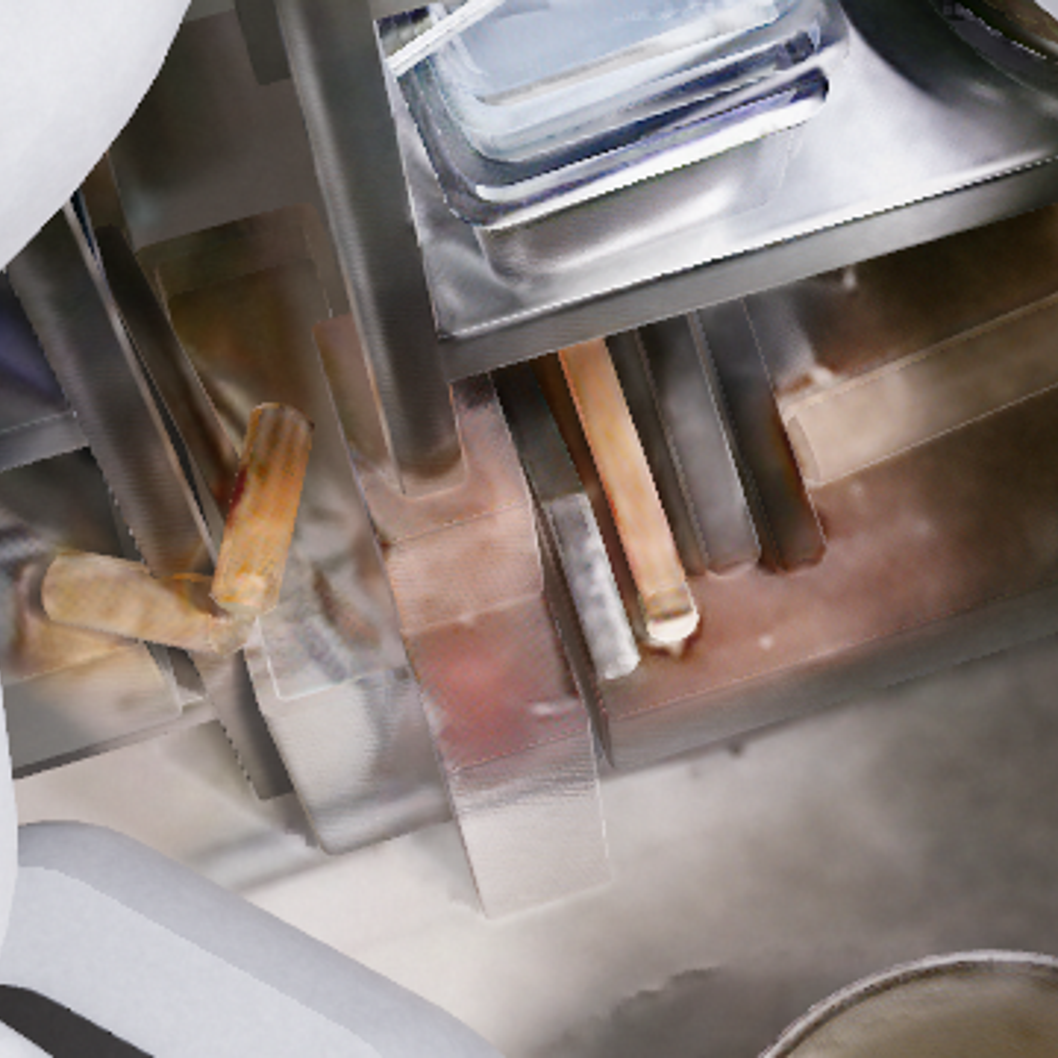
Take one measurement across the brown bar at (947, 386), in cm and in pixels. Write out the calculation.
Actual span ≈ 4.4 cm
Endpoints: (931, 347), (963, 423)
Apparent span = sqrt((963 - 931)^2 + (423 - 347)^2) = 82 px
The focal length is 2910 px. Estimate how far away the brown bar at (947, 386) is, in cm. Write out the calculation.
Distance = focal length * actual span / apparent span = 2910 * 4.4 / 82 = 156.1 cm
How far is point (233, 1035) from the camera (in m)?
1.418
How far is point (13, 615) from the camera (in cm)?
150.5
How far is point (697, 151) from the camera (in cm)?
121.7
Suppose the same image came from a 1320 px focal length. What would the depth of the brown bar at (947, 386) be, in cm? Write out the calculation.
Distance = focal length * actual span / apparent span = 1320 * 4.4 / 82 = 70.8 cm
